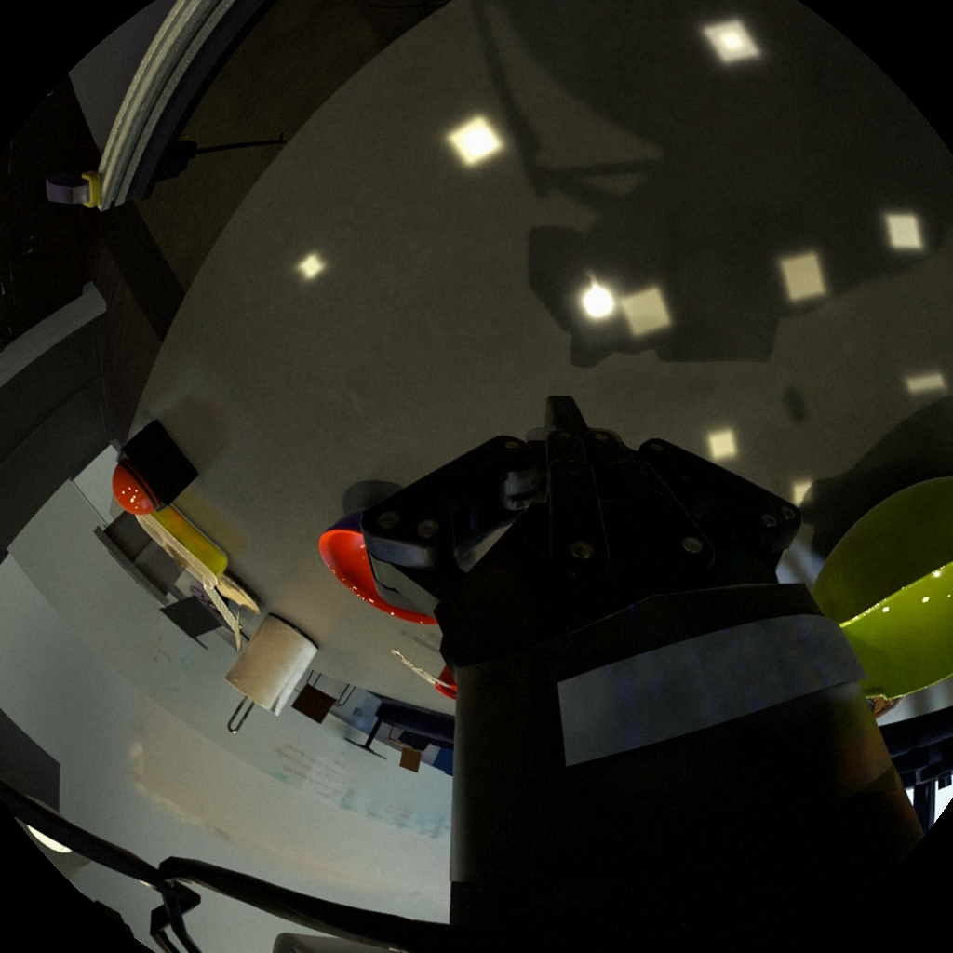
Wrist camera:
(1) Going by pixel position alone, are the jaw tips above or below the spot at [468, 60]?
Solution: below
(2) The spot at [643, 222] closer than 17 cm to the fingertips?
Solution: yes
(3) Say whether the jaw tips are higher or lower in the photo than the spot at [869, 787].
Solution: higher
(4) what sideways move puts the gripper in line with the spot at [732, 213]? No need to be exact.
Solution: right: 7 cm
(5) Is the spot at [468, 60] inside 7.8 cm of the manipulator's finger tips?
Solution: no
